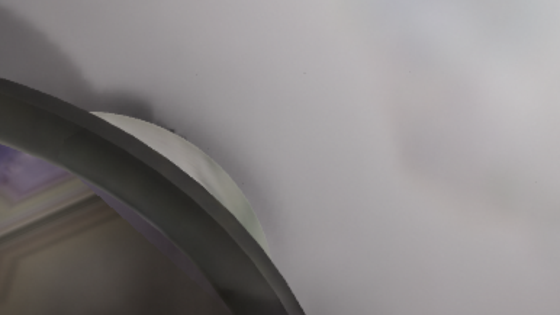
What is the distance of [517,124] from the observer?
16.8 centimetres

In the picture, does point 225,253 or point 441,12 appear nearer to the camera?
point 225,253

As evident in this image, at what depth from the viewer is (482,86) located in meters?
0.166

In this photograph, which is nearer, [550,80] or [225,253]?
[225,253]

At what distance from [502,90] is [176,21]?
0.268 ft

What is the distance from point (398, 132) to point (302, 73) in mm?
28

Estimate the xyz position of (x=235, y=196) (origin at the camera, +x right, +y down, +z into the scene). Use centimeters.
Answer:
(-1.0, 0.9, 16.1)

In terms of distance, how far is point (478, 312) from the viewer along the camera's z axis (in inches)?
7.15

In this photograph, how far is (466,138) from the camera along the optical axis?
0.557ft

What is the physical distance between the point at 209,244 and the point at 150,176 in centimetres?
1.1

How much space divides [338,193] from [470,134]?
3.6 centimetres

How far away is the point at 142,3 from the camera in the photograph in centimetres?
16.6

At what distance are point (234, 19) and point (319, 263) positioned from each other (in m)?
0.067

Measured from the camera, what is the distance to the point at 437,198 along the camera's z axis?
6.86 inches

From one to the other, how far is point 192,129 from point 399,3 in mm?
60

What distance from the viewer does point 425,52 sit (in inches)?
6.50

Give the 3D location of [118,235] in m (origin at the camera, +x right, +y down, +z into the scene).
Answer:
(-0.043, 0.021, 0.181)

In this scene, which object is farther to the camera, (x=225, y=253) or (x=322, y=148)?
(x=322, y=148)

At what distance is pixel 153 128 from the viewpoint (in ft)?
0.530

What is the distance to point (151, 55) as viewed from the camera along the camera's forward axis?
169 mm

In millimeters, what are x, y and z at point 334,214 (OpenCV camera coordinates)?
(14, 15, 177)
